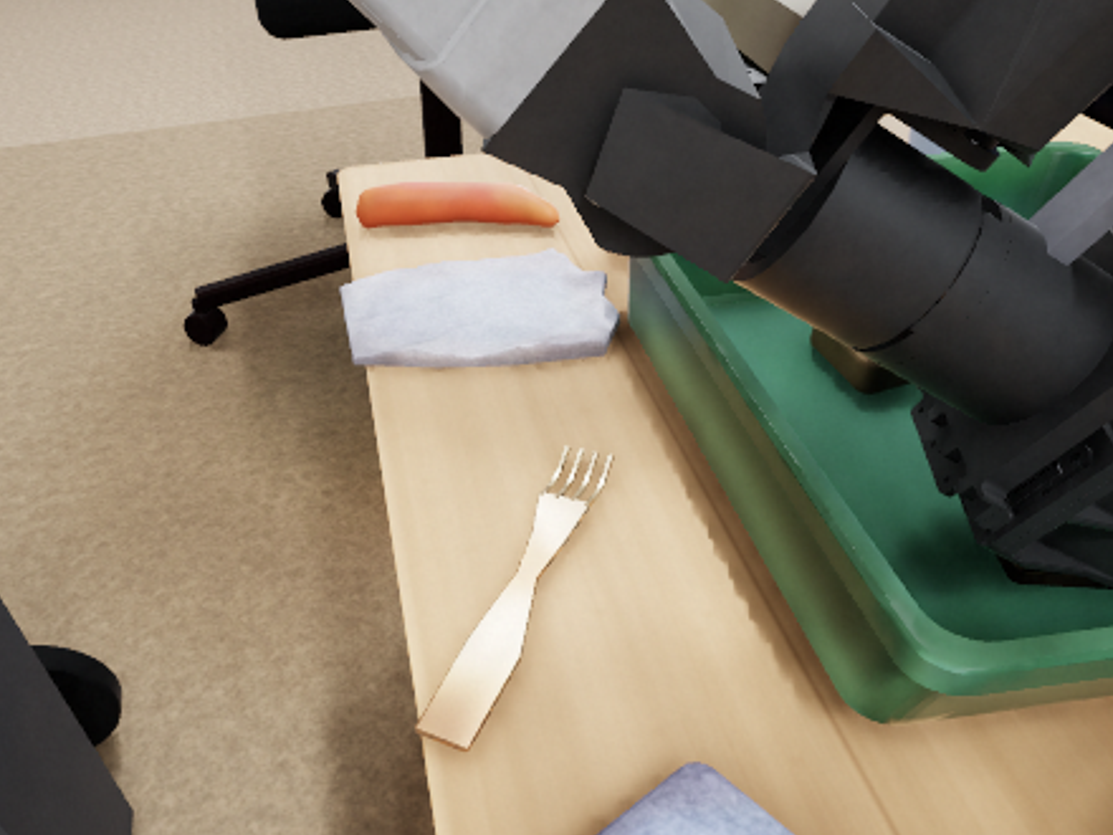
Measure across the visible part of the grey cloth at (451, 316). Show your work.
True size ≈ 15.0 cm
Edge pixels: (346, 329), (606, 298)
Apparent size = √((606 − 346)² + (329 − 298)²) = 262 px
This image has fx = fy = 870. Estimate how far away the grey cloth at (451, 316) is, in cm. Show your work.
Distance from the camera = focal length × true size / apparent size = 870 × 15.0 / 262 = 49.8 cm
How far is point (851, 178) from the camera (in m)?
0.239
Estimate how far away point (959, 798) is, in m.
0.279
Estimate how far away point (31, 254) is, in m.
1.620
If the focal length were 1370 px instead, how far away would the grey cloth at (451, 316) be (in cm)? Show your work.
Distance from the camera = focal length × true size / apparent size = 1370 × 15.0 / 262 = 78.4 cm
